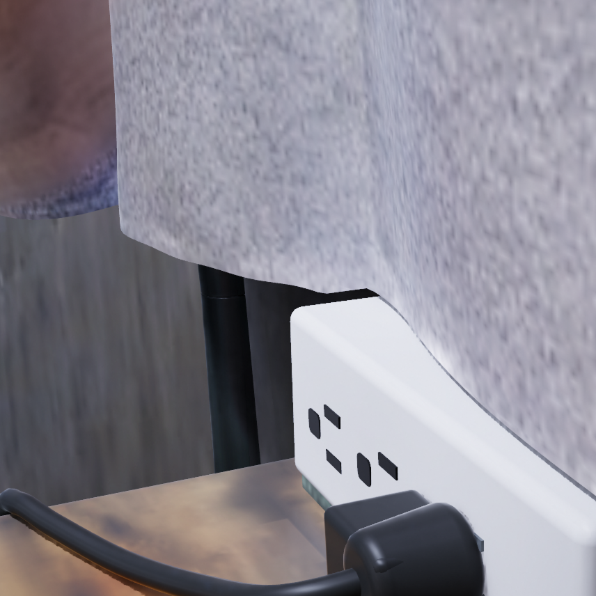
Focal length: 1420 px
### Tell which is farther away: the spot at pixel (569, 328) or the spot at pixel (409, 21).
The spot at pixel (409, 21)

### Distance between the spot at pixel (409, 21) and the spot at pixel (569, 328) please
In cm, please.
7.9 centimetres

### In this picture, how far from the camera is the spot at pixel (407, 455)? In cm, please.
29.3 centimetres

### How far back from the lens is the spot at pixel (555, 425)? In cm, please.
24.7 centimetres

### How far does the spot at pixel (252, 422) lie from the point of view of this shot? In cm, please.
55.5 centimetres

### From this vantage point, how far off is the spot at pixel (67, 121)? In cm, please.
61.3 centimetres

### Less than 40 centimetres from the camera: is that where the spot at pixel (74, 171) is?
No

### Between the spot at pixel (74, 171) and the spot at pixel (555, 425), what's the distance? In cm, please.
41.4 centimetres

